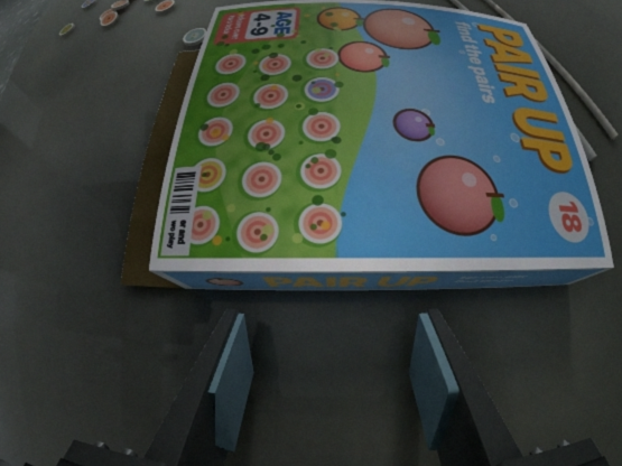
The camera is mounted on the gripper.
Right now, the colourful game box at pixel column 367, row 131 is 8.1 centimetres from the gripper tips.
Centering the tool tip on the chopstick at pixel column 576, row 85 calls for a sideways translation of 17.1 centimetres right.
Depth-wise, along the approach, the chopstick at pixel column 576, row 85 lies in front of the fingers by 11.1 centimetres.
In the wrist camera view, aligning the jaws with point column 256, row 227 takes a move of 2.6 centimetres left and 4.1 centimetres up.
Centering the claw on point column 8, row 271 means moving it 20.0 centimetres left and 1.1 centimetres up.
To center on point column 400, row 322, the arm must translate right.
